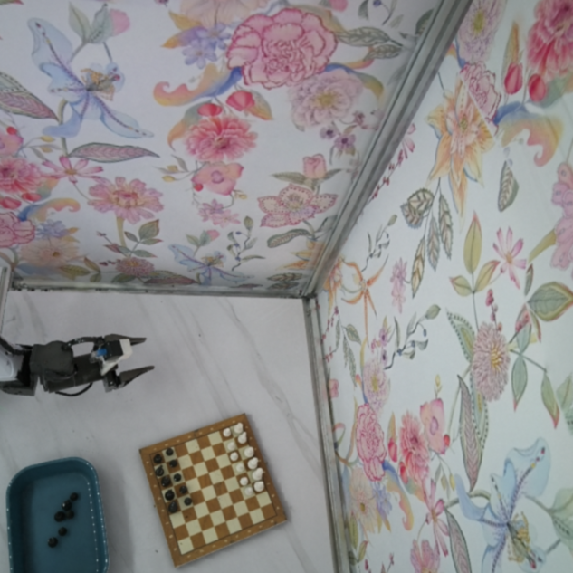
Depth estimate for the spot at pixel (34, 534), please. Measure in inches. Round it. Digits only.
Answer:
43
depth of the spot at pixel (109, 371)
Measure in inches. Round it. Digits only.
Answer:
44
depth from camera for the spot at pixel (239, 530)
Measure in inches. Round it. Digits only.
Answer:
46
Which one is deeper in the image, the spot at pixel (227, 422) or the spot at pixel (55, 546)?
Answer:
spot at pixel (227, 422)
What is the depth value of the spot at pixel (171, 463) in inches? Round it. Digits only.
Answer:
47
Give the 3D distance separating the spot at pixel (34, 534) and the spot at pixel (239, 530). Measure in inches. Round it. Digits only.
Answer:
15
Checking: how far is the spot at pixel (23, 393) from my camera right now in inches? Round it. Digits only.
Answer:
42
